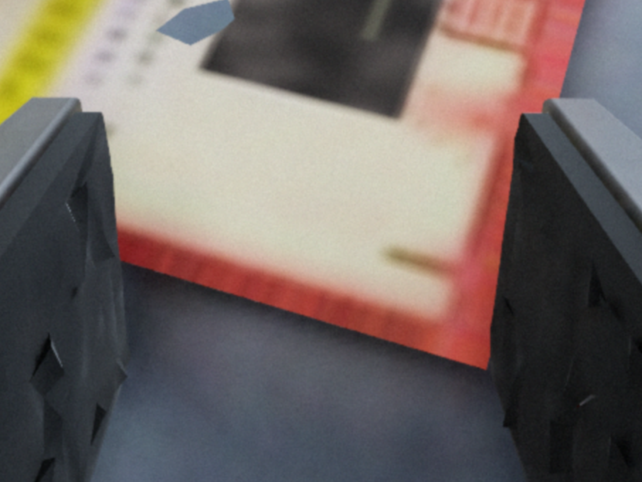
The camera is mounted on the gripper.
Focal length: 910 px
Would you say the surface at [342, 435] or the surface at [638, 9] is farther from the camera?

the surface at [638, 9]

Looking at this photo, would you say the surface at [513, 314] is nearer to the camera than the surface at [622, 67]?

yep

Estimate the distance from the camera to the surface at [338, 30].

113 millimeters

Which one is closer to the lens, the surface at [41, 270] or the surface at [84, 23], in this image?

the surface at [41, 270]

